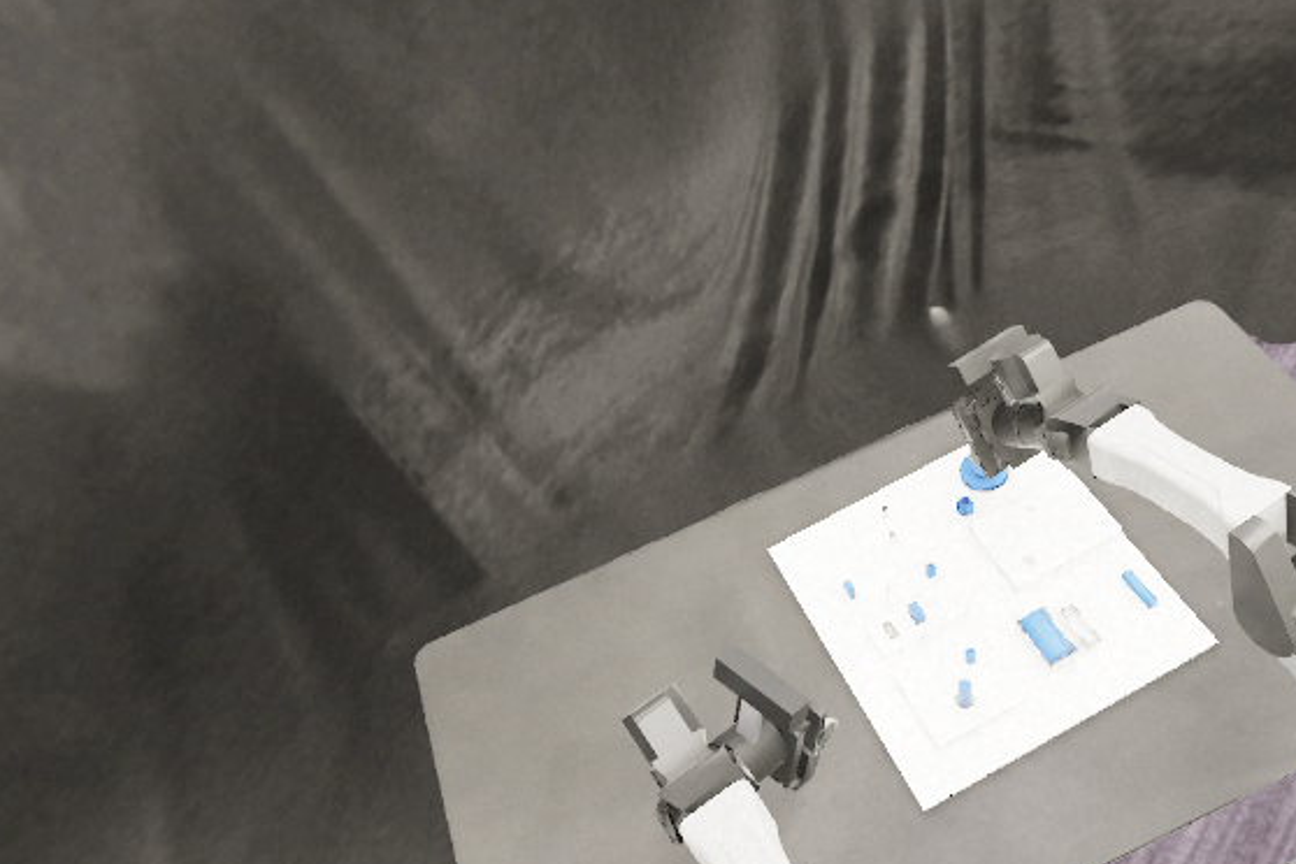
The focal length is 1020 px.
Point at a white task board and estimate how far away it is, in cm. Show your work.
Location: (1062, 537)
Opposite edges: (845, 680), (1117, 524)
Size in pixels = √((1117 − 845)² + (680 − 524)²) = 314 px
Actual size ≈ 38.0 cm
Distance = focal length × actual size ÷ size in pixels = 1020 × 38.0 ÷ 314 = 123.4 cm
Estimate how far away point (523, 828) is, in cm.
118.0
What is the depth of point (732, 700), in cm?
122.4
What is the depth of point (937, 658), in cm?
119.2
